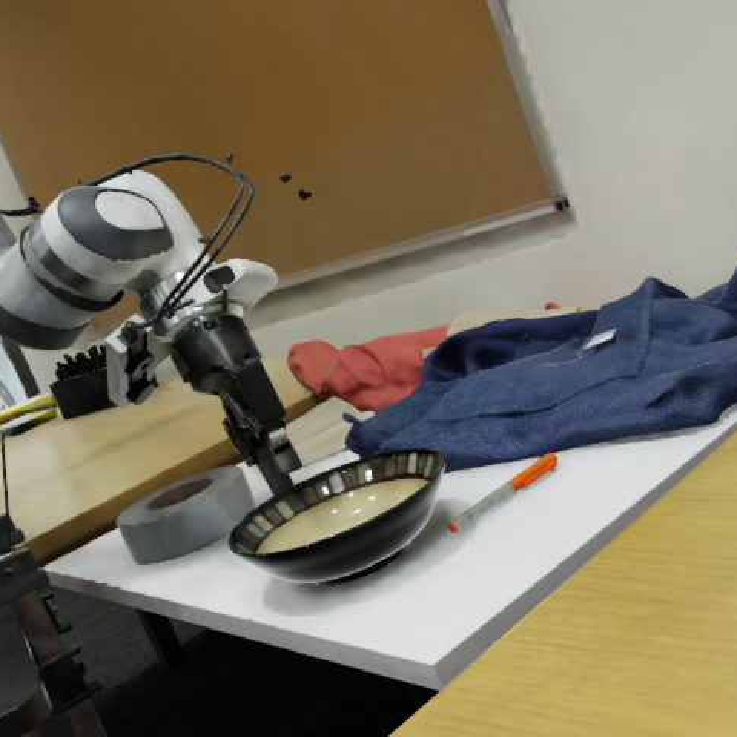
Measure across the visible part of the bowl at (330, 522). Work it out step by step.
Physical size: about 16.7 cm
Edge pixels: (248, 562), (439, 486)
Size in pixels = sqrt((439 - 248)^2 + (562 - 486)^2) = 206 px
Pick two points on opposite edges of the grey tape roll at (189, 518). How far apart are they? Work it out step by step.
Physical size: about 14.3 cm
Edge pixels: (124, 543), (250, 489)
Size in pixels = sqrt((250 - 124)^2 + (543 - 489)^2) = 137 px
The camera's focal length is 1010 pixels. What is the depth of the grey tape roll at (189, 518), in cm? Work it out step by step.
Depth = focal length * physical size / size in pixels = 1010 * 14.3 / 137 = 105.4 cm
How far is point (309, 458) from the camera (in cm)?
128.8
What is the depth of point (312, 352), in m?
1.564
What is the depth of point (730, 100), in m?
1.286
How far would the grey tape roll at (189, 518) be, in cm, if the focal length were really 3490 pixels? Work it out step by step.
Depth = focal length * physical size / size in pixels = 3490 * 14.3 / 137 = 364.3 cm
